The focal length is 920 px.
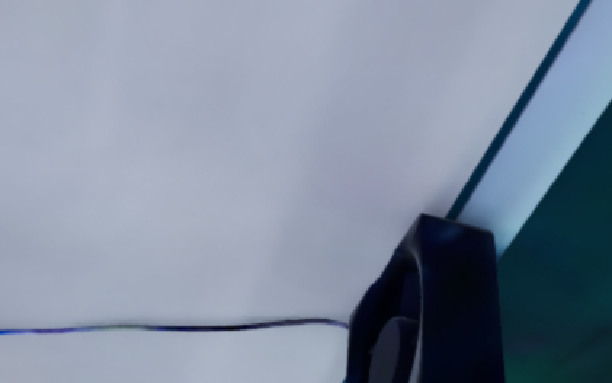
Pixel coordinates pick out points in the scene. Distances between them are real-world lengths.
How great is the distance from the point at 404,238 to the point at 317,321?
0.097 metres

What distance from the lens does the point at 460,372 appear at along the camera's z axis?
0.425 metres

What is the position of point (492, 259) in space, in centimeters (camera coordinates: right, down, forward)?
(9.5, 3.5, 47.2)

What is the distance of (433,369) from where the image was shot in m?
0.423

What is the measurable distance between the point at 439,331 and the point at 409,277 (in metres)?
0.074

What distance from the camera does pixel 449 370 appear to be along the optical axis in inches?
16.71

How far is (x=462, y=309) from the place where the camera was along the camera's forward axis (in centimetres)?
44.8

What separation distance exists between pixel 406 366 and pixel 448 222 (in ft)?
0.251

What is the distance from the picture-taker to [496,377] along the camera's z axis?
0.429 m

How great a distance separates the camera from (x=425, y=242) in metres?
0.467

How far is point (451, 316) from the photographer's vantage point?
0.443 metres

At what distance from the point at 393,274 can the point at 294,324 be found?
0.076 metres

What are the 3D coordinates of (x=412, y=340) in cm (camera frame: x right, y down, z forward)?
(5.4, 7.5, 47.1)

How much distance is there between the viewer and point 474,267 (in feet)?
1.528

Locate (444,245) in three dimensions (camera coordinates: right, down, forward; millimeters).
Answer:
(70, 27, 469)

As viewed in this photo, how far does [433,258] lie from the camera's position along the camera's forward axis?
0.462 m
